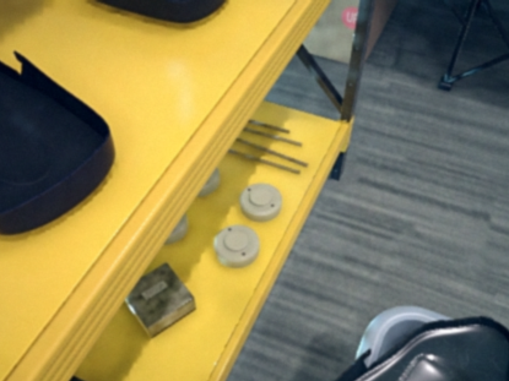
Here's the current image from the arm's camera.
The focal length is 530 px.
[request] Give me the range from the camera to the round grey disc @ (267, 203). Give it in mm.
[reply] 1133 mm
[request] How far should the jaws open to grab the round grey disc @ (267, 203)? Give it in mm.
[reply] 92 mm
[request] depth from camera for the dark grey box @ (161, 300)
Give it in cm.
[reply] 96.8 cm
